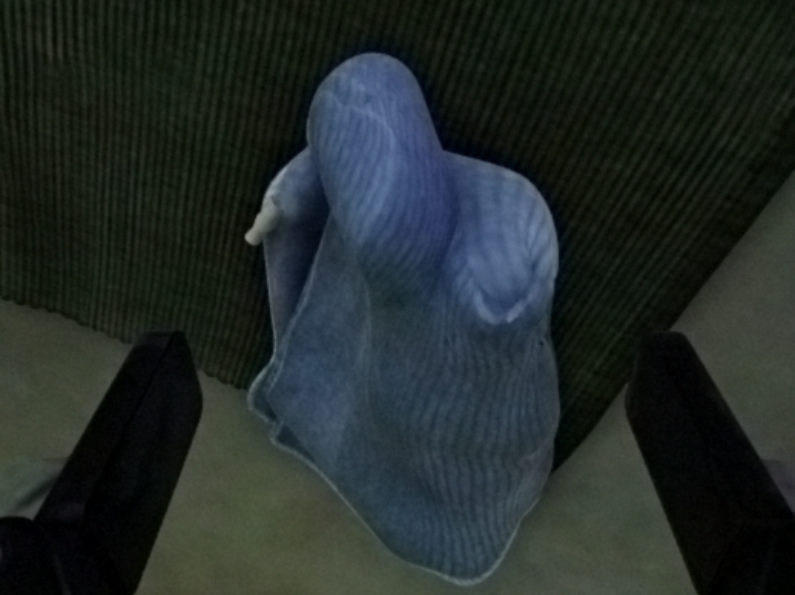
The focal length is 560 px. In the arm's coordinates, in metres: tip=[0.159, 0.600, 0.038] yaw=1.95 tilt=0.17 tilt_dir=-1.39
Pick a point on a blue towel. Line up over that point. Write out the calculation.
Blue towel: pixel (444, 333)
Spot straight below the gripper: (418, 304)
Error right in the image ≈ 0.007 m
Error up in the image ≈ -0.008 m
Image right, in the arm's axes = (cos(yaw), sin(yaw)) = (cos(1.95), sin(1.95)) = (-0.370, 0.929)
Image up, in the arm's axes = (-sin(yaw), cos(yaw)) = (-0.929, -0.370)
Move = error right × image right + error up × image up = 0.007 × (-0.370, 0.929) + (-0.008) × (-0.929, -0.370) = (0.005, 0.009) m
Target = tip + move = (0.159, 0.600) + (0.005, 0.009) = (0.164, 0.609) m
Length of the move = √(0.005² + 0.009²) = 0.010 m
Already lined up (within 0.02 m)? 0.010 < 0.02, so yes
